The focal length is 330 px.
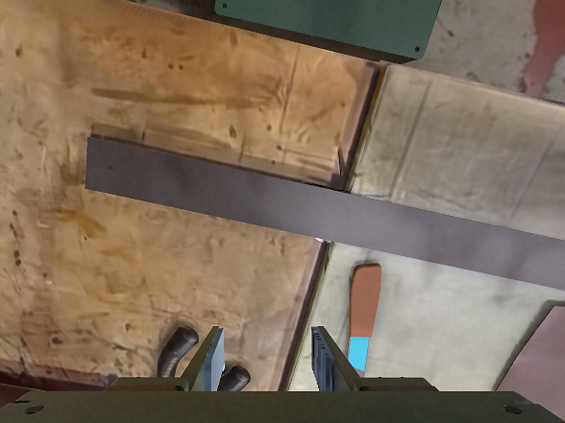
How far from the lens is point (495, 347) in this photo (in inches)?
14.21

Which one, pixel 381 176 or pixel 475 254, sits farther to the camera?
pixel 475 254

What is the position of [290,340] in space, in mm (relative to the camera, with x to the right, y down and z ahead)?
(8, 147, 379)

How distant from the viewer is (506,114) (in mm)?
284

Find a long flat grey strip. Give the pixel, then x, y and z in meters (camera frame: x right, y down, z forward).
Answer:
[394, 237], at (0.104, 0.024, 0.314)

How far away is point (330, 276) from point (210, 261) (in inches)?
4.89

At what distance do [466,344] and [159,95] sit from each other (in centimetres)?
39.7

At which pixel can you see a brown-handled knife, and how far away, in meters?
(370, 275), 0.319 meters

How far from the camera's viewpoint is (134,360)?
1.255 ft

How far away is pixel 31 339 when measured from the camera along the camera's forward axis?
1.209 feet

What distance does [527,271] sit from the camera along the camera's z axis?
1.081 feet

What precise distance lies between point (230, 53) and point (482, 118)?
0.222 meters

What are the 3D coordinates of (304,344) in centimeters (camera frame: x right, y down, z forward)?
(2.2, 14.2, 35.5)

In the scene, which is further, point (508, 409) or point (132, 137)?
point (132, 137)

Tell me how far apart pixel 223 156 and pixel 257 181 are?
4.6 centimetres

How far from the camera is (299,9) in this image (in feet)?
2.506

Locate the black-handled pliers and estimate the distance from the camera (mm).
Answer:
(183,335), 350 mm

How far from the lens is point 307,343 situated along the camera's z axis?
354 millimetres

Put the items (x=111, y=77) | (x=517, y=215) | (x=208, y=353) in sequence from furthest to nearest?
(x=517, y=215)
(x=111, y=77)
(x=208, y=353)

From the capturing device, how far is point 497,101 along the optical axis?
0.920ft
